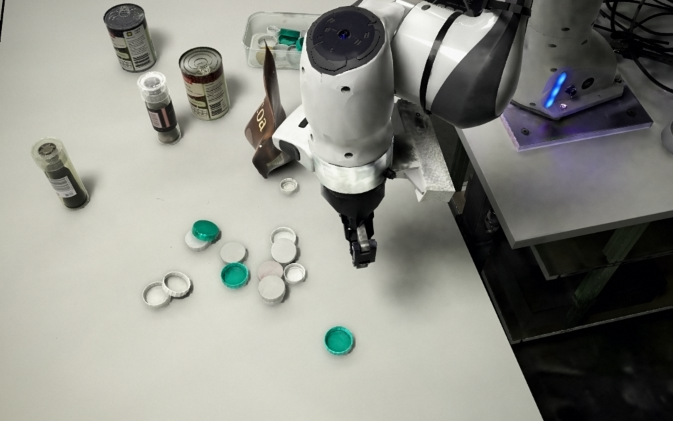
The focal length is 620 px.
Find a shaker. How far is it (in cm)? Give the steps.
Position in the image: (51, 154)
Endpoints: (48, 180), (73, 166)
Size in the image = sqrt((73 - 48)^2 + (180 - 166)^2) = 29 px
True size: about 4.2 cm
Depth = focal length * true size / size in the image = 620 * 4.2 / 29 = 89.8 cm
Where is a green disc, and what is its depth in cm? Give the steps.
Position in the image: (341, 339)
Endpoints: (338, 326), (338, 355)
Size in the image = 355 - 326 = 29 px
True size: about 4.3 cm
Depth = focal length * true size / size in the image = 620 * 4.3 / 29 = 91.9 cm
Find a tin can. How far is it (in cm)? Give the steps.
Position in the image: (204, 72)
Endpoints: (197, 46), (210, 121)
Size in the image = sqrt((210 - 197)^2 + (121 - 46)^2) = 76 px
True size: about 13.2 cm
Depth = focal length * true size / size in the image = 620 * 13.2 / 76 = 107.7 cm
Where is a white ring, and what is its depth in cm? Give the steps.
Position in the image: (172, 287)
Endpoints: (161, 284), (190, 284)
Size in the image = 190 - 161 = 29 px
True size: about 4.2 cm
Depth = focal length * true size / size in the image = 620 * 4.2 / 29 = 89.8 cm
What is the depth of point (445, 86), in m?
0.569
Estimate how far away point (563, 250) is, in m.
1.304
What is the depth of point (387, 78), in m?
0.547
